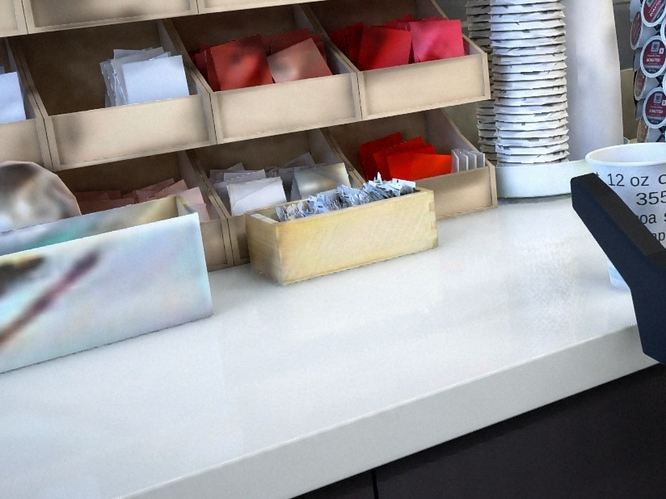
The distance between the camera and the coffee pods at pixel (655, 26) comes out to 48 in.
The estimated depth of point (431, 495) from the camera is 28 in.
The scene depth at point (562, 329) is 30 in.
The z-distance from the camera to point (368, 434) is 26 in.
